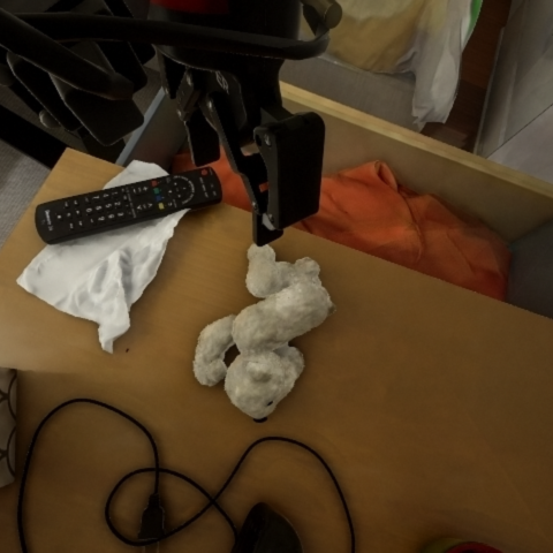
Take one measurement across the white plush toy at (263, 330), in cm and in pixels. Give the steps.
Actual size ~ 17.1 cm
Opposite edges: (227, 393), (306, 257)
Apparent size = sqrt((306 - 227)**2 + (393 - 257)**2) = 157 px
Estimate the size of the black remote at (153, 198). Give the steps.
Actual size ~ 21.5 cm
Opposite edges: (35, 226), (221, 183)
Apparent size = sqrt((221 - 35)**2 + (226 - 183)**2) = 191 px
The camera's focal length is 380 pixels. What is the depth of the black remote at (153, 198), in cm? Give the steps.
Distance from the camera = focal length * actual size / apparent size = 380 * 21.5 / 191 = 42.8 cm
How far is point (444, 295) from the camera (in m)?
0.502
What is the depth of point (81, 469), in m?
0.379
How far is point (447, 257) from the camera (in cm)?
72.7
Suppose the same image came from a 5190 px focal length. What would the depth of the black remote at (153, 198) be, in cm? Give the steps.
Distance from the camera = focal length * actual size / apparent size = 5190 * 21.5 / 191 = 584.2 cm
